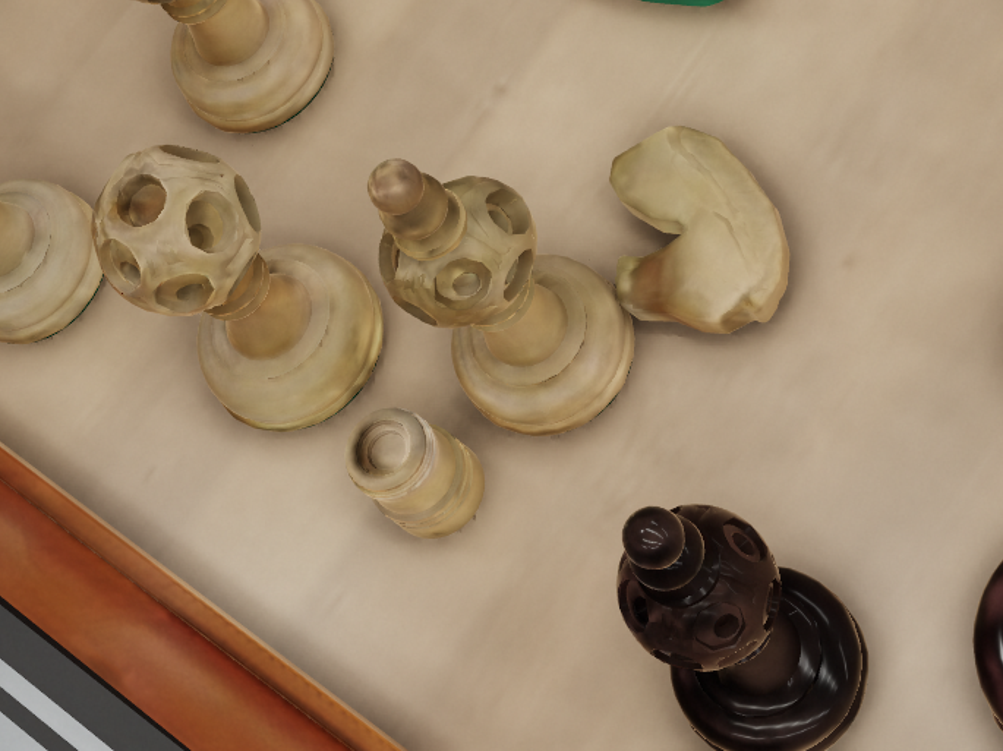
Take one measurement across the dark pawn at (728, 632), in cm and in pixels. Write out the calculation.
Actual size ≈ 2.4 cm
Edge pixels: (673, 688), (792, 569)
Size in the image = √((792 - 673)² + (688 - 569)²) = 168 px
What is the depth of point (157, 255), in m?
0.348
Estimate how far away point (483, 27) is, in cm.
41.2
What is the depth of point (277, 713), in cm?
35.2
